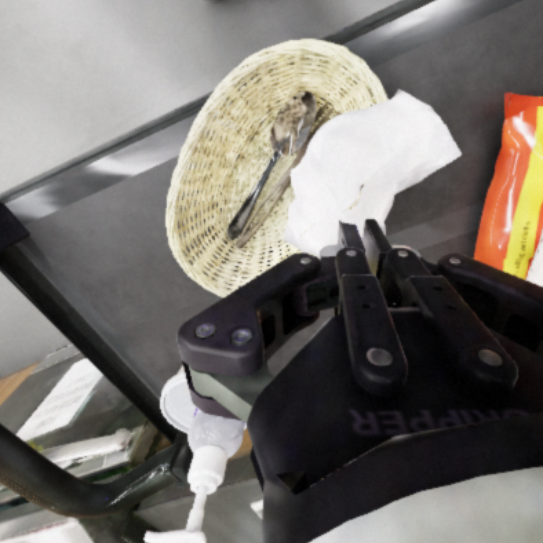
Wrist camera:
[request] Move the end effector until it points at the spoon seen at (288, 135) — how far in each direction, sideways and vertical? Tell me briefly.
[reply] Approximately 1.5 in left and 1.2 in up.
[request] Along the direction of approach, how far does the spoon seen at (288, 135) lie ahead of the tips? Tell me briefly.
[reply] About 5.8 in along the axis.
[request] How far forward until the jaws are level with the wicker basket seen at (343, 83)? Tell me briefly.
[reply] 4.8 in more.
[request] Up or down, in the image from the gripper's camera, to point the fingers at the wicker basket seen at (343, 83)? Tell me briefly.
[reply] Up, in the image.
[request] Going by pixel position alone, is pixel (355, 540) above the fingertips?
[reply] No.
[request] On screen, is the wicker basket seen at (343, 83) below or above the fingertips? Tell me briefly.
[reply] In the image, the wicker basket seen at (343, 83) is above the fingertips.
